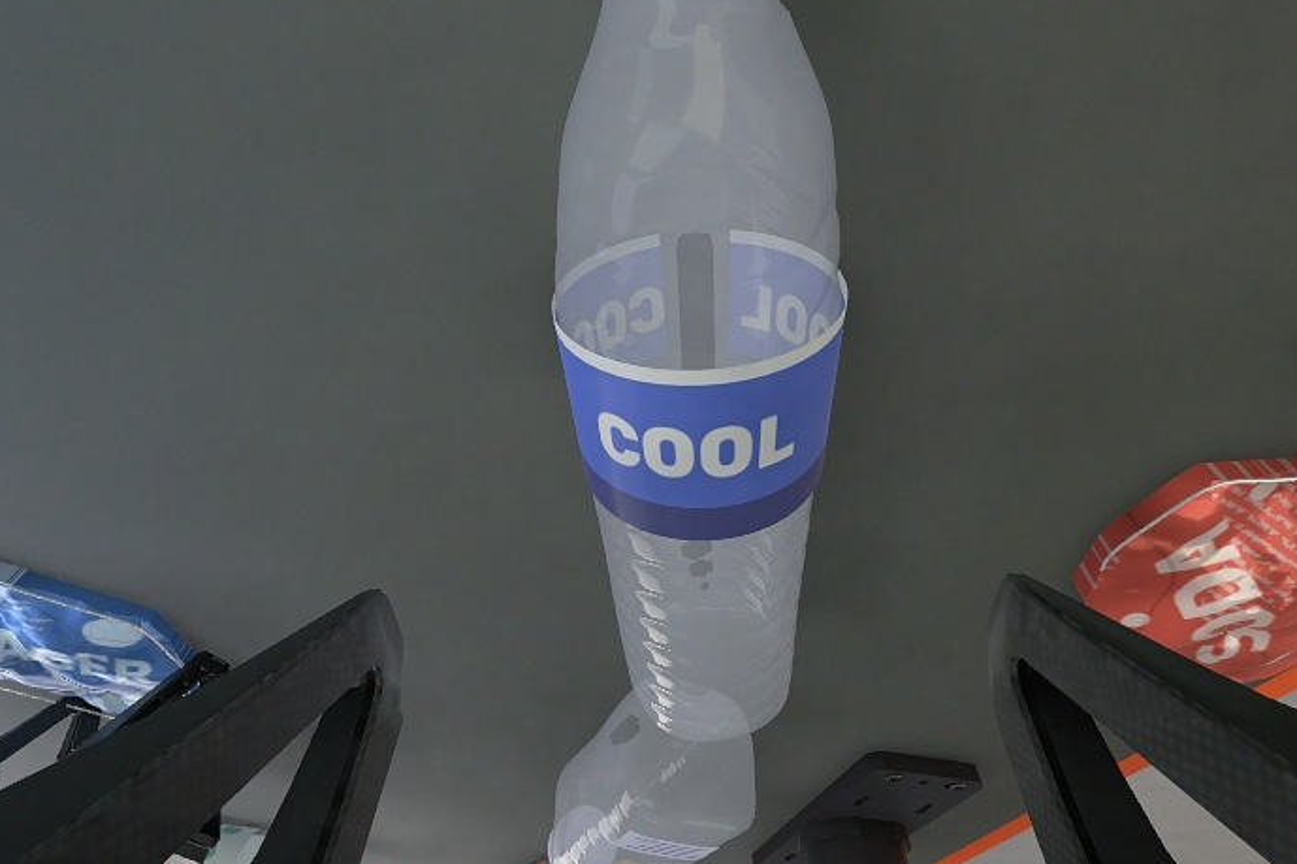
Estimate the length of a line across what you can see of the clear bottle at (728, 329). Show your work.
True size: about 5.7 cm
Edge pixels: (555, 329), (843, 329)
Size in the image = 843 - 555 = 288 px
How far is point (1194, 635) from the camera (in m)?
0.235
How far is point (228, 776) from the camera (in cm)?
6.5
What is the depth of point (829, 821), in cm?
38.6
